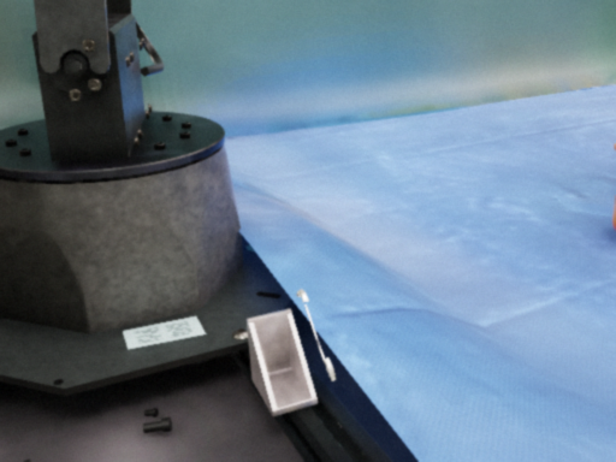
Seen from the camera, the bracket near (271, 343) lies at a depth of 11.0 inches.
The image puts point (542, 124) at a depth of 30.3 inches.
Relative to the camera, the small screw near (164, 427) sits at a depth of 11.2 inches.
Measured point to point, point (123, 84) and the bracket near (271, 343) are 5.2 inches apart.
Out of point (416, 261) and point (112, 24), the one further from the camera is point (416, 261).
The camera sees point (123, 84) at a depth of 12.0 inches.
